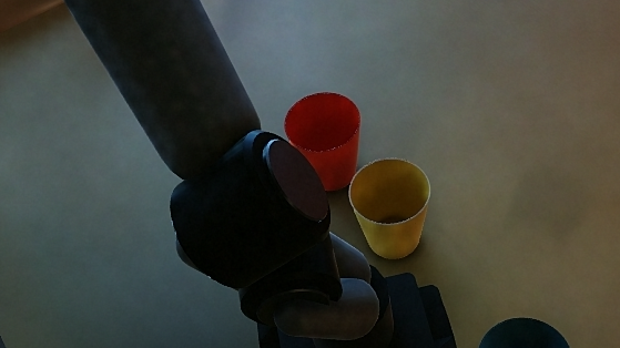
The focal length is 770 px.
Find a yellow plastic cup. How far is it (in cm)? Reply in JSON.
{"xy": [387, 226], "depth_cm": 71.4}
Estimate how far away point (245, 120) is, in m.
0.375
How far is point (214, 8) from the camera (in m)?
1.002
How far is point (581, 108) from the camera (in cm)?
86.5
